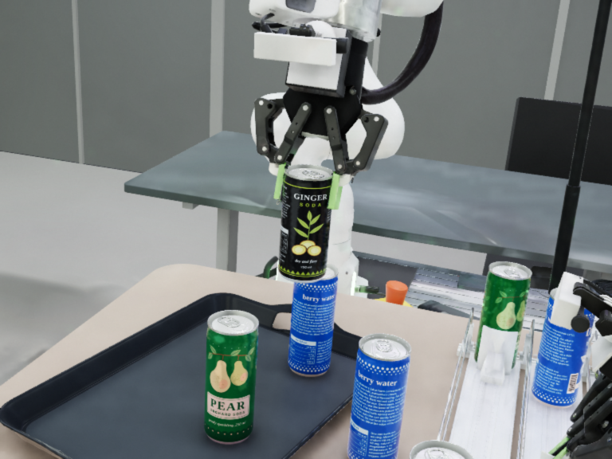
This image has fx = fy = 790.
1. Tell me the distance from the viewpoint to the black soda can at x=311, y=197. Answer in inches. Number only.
31.2
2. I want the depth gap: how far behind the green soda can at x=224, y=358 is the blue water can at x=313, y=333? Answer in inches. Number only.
6.0
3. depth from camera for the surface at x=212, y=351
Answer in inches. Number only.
30.8
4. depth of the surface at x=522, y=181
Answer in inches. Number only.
79.9
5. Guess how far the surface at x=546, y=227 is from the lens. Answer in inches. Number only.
66.9
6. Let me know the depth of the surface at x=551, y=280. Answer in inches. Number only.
54.7
